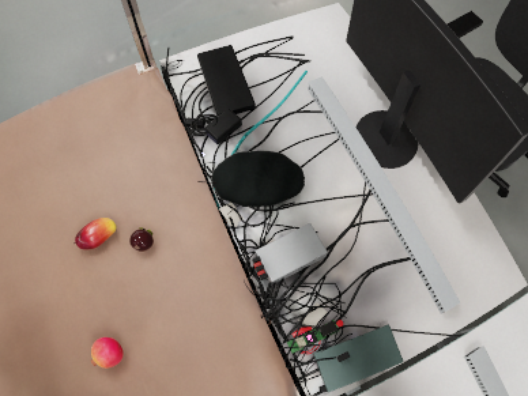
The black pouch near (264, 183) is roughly 163 mm across.
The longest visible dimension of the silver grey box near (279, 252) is 182 mm.
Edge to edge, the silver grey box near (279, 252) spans 97 mm.
